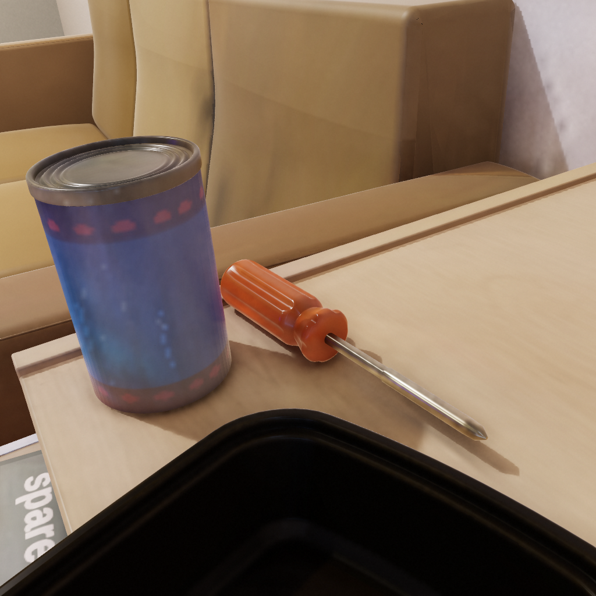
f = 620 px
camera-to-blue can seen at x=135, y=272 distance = 262 mm
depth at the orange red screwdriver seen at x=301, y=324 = 316 mm
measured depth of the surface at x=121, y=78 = 1698 mm
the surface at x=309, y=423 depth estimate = 222 mm
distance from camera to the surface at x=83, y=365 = 340 mm
